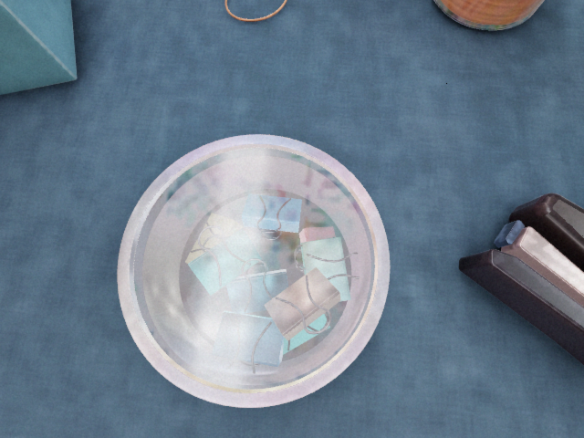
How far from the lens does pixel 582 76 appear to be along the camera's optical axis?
0.210 metres

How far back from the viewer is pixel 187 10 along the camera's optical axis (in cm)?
22.3

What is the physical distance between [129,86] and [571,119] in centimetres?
28.6

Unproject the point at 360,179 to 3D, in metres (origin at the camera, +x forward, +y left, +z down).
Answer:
(0.191, -0.042, -0.024)

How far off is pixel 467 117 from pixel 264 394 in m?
0.198

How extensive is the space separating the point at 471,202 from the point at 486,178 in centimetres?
1.9

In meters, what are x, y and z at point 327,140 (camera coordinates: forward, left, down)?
(0.198, -0.022, -0.049)

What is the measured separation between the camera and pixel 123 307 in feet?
0.378

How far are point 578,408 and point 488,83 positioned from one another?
19.2 centimetres

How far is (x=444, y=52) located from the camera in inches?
8.45

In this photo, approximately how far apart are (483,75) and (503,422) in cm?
20.5

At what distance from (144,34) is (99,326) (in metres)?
0.191

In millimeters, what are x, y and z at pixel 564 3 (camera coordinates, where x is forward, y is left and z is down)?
(226, -194, -154)

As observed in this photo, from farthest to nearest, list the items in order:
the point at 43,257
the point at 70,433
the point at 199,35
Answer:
the point at 199,35 → the point at 43,257 → the point at 70,433

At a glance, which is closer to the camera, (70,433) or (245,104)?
(70,433)

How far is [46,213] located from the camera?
0.185m

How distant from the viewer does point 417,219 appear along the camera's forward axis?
0.607 ft

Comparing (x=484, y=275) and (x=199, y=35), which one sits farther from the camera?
(x=199, y=35)

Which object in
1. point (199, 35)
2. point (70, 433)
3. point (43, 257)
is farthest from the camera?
point (199, 35)

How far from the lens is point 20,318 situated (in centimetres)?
17.1

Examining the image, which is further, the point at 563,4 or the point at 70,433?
the point at 563,4

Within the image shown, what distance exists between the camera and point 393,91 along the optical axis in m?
0.207

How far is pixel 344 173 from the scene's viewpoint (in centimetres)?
12.9
